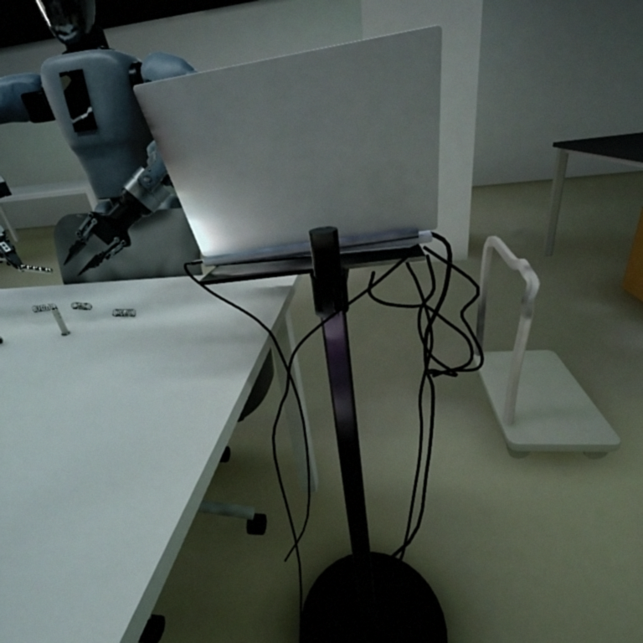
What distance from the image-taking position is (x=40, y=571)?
13.67 inches

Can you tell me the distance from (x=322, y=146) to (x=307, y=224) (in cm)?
11.1

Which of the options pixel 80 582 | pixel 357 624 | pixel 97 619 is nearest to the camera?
pixel 97 619

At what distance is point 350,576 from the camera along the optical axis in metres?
0.999

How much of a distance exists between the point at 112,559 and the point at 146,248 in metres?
0.893

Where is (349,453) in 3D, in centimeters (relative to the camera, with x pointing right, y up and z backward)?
(4.6, -21.8, -63.9)

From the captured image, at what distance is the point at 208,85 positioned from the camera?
1.511 ft

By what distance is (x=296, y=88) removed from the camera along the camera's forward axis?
1.494 ft

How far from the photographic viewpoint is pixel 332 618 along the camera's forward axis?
3.008ft

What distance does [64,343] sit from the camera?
759mm

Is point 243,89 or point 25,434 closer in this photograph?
point 243,89

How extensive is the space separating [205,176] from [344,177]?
0.191 metres

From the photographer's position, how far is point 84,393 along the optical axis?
0.594 meters

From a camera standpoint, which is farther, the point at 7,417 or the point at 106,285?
the point at 106,285

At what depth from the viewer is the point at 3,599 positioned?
1.080 feet

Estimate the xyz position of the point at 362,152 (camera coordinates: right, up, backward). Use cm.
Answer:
(5.3, 21.7, -49.7)

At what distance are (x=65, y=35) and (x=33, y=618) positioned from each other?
1273mm
